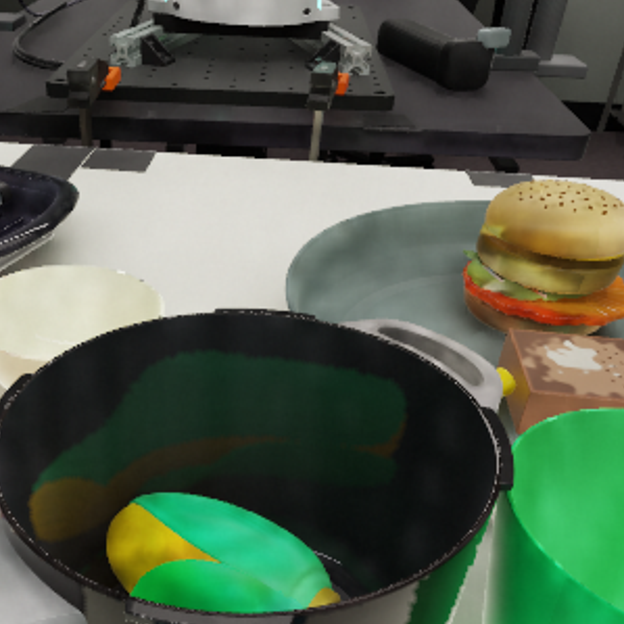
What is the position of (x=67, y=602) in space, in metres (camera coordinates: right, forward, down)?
(-0.046, 0.135, 0.054)

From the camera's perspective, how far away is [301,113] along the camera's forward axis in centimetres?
69.2

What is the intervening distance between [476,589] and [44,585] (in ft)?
0.525

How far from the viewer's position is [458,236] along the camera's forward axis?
1.519 ft

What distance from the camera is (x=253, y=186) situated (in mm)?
572

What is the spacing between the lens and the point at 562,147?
2.240ft

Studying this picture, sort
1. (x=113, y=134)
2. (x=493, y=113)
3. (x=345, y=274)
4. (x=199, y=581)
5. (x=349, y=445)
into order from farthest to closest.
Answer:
(x=493, y=113), (x=113, y=134), (x=345, y=274), (x=349, y=445), (x=199, y=581)

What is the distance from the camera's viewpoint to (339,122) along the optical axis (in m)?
0.676

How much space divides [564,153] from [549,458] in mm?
525

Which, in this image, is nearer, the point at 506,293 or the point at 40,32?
the point at 506,293

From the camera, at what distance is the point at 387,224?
1.445 ft

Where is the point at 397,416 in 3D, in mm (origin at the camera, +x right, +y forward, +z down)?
(23, 219, 29)

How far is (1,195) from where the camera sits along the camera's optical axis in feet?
1.545

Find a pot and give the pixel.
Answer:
(84,443)

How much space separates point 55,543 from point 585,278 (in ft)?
0.882

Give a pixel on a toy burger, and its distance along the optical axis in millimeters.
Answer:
(545, 286), 378 millimeters

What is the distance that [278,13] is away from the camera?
75.9cm

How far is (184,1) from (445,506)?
67.5 cm

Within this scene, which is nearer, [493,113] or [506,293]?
[506,293]
